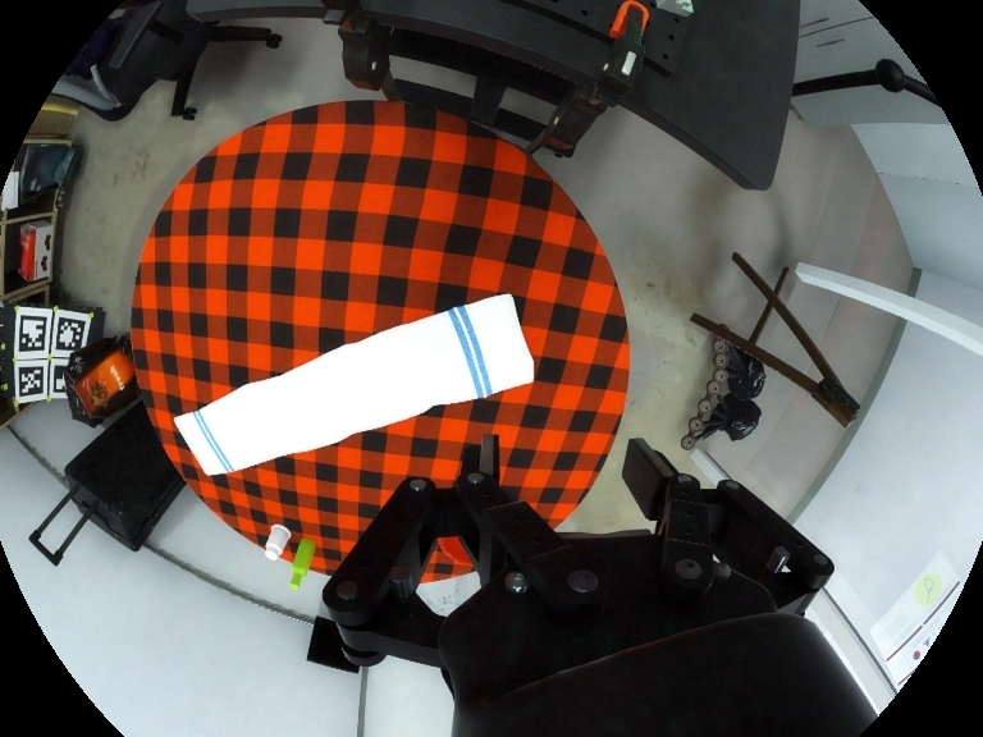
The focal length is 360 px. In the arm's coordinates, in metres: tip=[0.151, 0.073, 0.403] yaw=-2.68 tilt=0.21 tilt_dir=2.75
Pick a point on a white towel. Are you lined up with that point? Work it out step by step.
White towel: pixel (401, 355)
Going straight down, the gripper lands at: (492, 301)
Gap right in the image ≈ -0.124 m
Gap up in the image ≈ -0.077 m
Image right, in the arm's axes = (cos(yaw), sin(yaw)) = (cos(-2.68), sin(-2.68)) = (-0.895, -0.445)
Image up, in the arm's axes = (-sin(yaw), cos(yaw)) = (0.445, -0.895)
Move = gap right × image right + gap up × image up = -0.124 × (-0.895, -0.445) + (-0.077) × (0.445, -0.895) = (0.077, 0.124) m
Goal = tip + move = (0.151, 0.073) + (0.077, 0.124) = (0.228, 0.197) m
Distance to move = √(0.077² + 0.124²) = 0.146 m
Lined up (within 0.02 m)? 0.146 ≥ 0.02, so no
